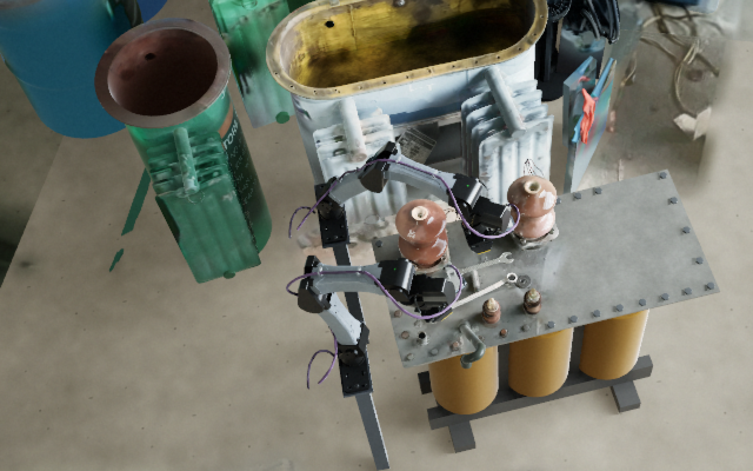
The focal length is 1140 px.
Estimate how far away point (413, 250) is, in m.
3.064
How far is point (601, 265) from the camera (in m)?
3.115
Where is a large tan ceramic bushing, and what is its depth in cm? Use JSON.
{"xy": [538, 193], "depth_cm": 297.4}
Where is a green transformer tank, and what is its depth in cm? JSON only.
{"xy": [150, 81], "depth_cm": 374.9}
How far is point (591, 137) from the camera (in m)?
4.113
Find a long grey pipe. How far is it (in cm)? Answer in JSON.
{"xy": [477, 343], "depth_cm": 275.1}
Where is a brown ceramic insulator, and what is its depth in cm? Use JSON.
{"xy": [420, 249], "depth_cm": 305.6}
